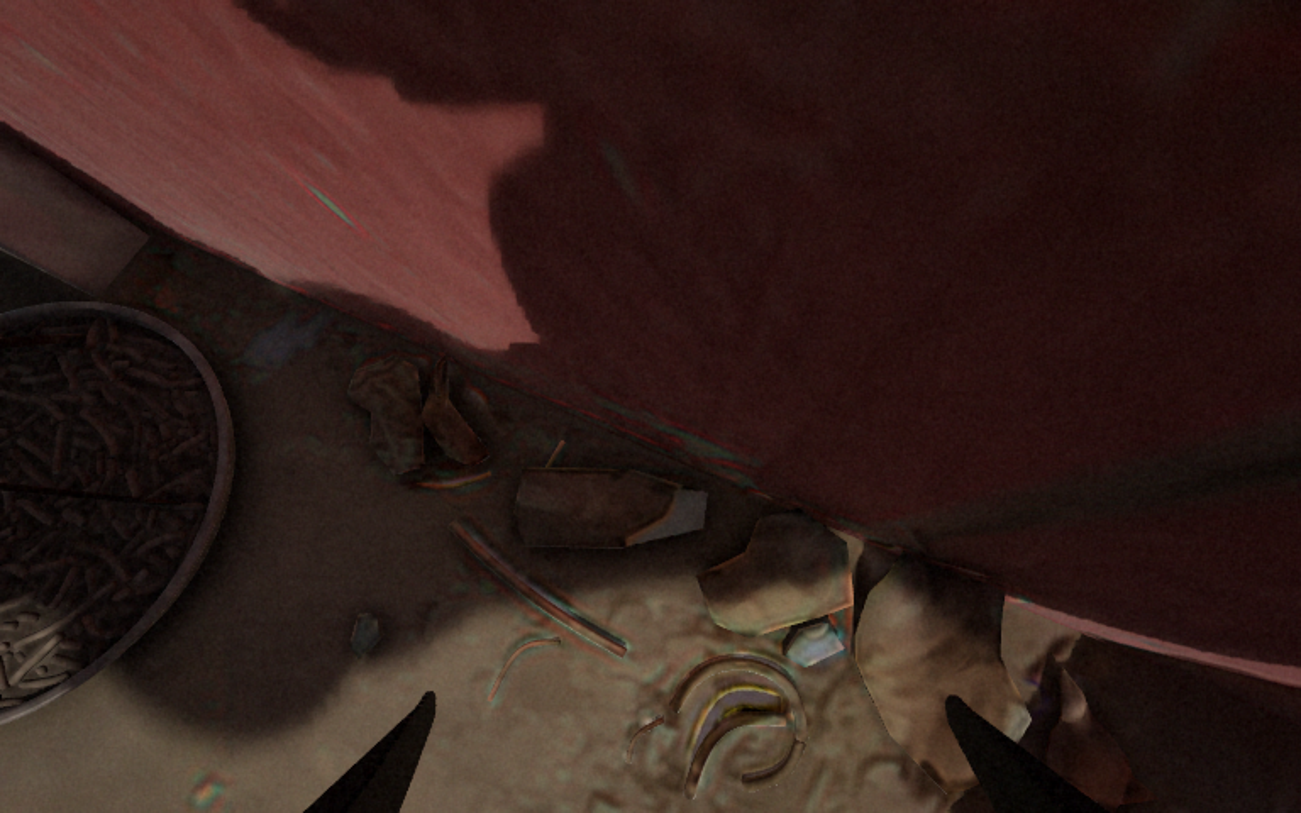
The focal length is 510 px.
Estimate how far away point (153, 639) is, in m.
0.187
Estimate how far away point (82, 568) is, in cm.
18.5
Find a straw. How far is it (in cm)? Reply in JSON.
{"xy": [459, 536], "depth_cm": 19.5}
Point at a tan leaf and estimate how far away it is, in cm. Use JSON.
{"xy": [769, 595], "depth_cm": 18.0}
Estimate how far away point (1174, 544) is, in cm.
10.0
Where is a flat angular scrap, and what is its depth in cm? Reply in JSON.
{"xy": [615, 510], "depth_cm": 19.2}
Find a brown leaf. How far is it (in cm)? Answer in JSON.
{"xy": [395, 446], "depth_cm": 20.2}
